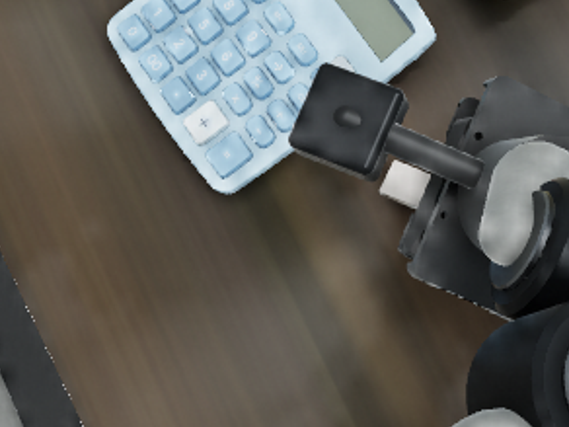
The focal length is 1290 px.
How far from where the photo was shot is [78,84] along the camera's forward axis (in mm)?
735

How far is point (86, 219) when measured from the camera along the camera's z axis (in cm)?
72.4

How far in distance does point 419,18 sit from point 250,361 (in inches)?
8.06

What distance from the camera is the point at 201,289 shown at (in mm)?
711

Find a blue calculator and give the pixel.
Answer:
(197,43)

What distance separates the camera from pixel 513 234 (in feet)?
1.592

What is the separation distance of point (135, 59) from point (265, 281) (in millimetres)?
145

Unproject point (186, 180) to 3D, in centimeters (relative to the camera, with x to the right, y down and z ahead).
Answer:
(-5.5, -1.8, 72.0)

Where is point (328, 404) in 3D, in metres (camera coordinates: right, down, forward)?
(0.023, 0.102, 0.694)

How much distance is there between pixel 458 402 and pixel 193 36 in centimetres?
24.6

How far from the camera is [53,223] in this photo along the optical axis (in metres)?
0.725

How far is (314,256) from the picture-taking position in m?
0.706

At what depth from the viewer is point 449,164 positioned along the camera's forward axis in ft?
1.871

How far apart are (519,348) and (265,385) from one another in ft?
0.898

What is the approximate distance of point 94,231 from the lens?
2.369ft
